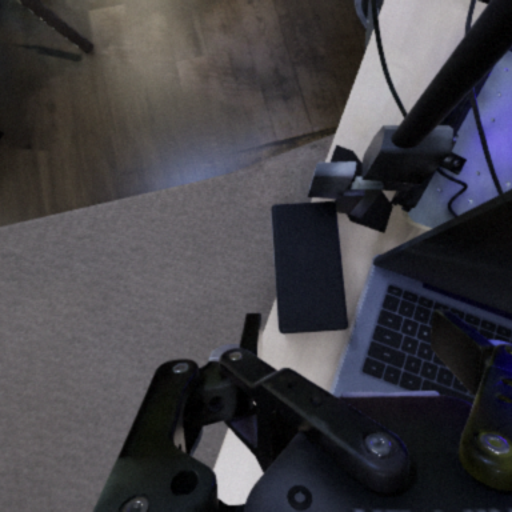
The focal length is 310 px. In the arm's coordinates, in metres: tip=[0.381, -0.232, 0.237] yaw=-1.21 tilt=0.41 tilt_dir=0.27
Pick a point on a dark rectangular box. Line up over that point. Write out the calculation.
Dark rectangular box: pixel (314, 259)
Spot straight below the gripper: (305, 310)
Gap right in the picture ≈ 0.010 m
Gap up in the picture ≈ 0.056 m
Picture right, in the arm's axes = (cos(yaw), sin(yaw)) = (cos(-1.21), sin(-1.21)) = (0.353, -0.936)
Picture up, in the arm's axes = (-sin(yaw), cos(yaw)) = (0.936, 0.353)
Move = gap right * picture right + gap up * picture up = 0.010 * (0.353, -0.936) + 0.056 * (0.936, 0.353) = (0.056, 0.010) m
Target = tip + move = (0.381, -0.232) + (0.056, 0.010) = (0.437, -0.222) m
Distance to move = sqrt(0.056^2 + 0.010^2) = 0.057 m
Already lined up (within 0.02 m)? 0.057 >= 0.02, so no
